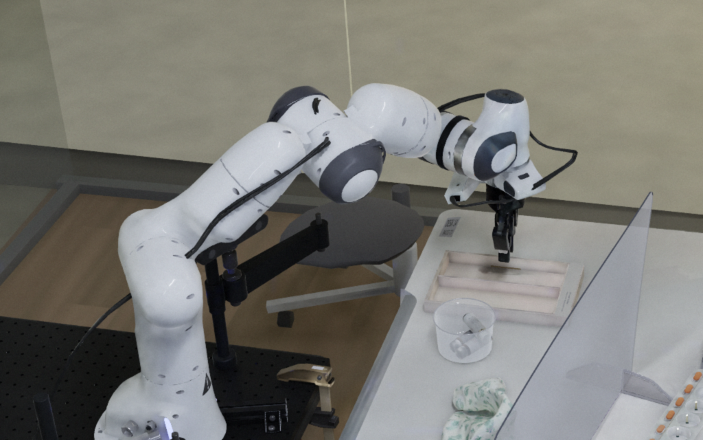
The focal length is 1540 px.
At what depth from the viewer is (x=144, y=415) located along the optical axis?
2.528m

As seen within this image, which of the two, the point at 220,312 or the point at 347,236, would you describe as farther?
the point at 347,236

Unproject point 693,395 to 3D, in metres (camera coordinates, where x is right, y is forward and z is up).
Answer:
(0.586, 2.640, -0.301)

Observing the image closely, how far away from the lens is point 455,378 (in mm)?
2795

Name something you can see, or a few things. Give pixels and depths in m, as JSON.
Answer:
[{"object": "clear round container", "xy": [454, 313], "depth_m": 2.889}, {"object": "clear countertop shield", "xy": [567, 402], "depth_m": 2.389}]

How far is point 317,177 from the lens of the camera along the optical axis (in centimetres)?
240.6

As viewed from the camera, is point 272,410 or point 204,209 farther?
point 272,410

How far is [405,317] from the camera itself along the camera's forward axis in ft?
9.742

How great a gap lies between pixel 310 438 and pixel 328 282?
26.69 inches

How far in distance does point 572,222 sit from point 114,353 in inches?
39.12

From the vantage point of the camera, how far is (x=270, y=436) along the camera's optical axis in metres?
2.649

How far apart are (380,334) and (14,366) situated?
4.759 feet

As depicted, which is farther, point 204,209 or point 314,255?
point 314,255

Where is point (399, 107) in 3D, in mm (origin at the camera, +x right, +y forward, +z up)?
(77, 2449, 179)

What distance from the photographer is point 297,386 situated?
2763 mm

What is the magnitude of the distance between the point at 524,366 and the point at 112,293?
6.146 feet

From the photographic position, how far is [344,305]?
426.4 cm

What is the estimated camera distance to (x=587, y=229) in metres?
3.183
